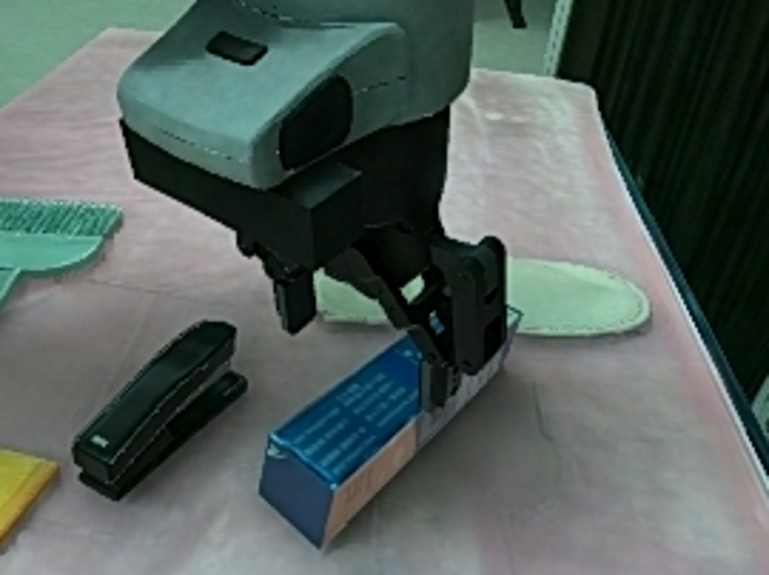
Operator: Longest side of the black stapler at (140, 411) — how long? Measure in centimeters. Answer in JSON.
Robot: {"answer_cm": 11.9}
Operator: Estimate the real-world distance between the green small brush at (78, 223) and the black stapler at (140, 411). Measure in centimeters. Answer in JSON.
Robot: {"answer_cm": 28.8}
Operator: Which is nearer to the camera, would you say: the green small brush at (78, 223) or the black stapler at (140, 411)? Answer in JSON.
Robot: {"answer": "black stapler"}
